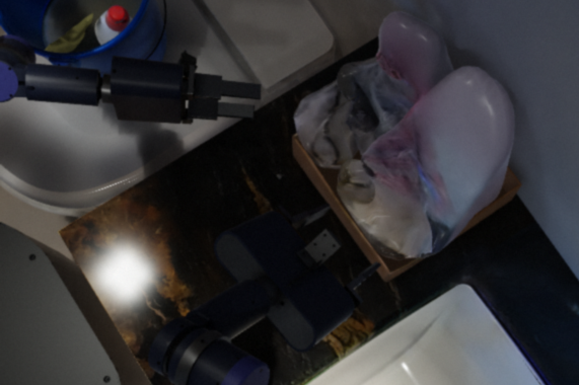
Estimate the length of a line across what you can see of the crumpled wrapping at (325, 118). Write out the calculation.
Physical size ≈ 10.5 cm
Edge pixels: (312, 93), (348, 160)
Size in pixels = √((348 − 312)² + (160 − 93)²) = 76 px
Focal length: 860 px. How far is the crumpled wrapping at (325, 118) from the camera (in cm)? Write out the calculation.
Depth = focal length × physical size / size in pixels = 860 × 10.5 / 76 = 118.8 cm
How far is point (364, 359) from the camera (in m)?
1.30
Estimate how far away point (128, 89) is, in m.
1.03
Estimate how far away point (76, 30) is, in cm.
155.7
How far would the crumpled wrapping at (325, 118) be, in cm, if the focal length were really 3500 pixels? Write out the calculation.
Depth = focal length × physical size / size in pixels = 3500 × 10.5 / 76 = 483.6 cm
